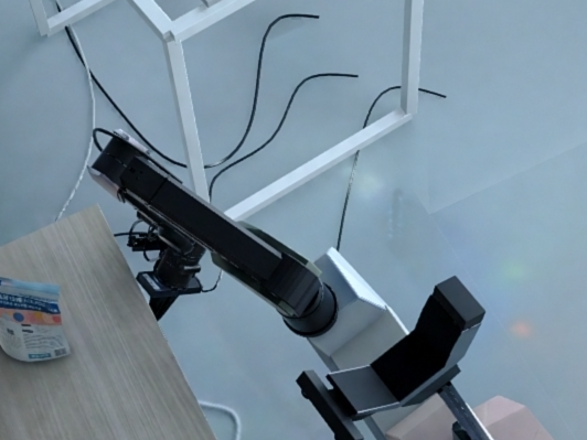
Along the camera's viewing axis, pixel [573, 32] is 3.46 meters out.
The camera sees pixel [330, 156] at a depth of 3.28 meters.
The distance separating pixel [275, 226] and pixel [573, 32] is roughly 0.87 meters.
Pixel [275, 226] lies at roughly 3.23 meters from the camera.
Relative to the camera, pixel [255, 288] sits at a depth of 2.08 meters.
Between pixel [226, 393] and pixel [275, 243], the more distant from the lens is pixel [226, 393].
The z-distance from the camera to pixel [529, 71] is 3.41 meters.
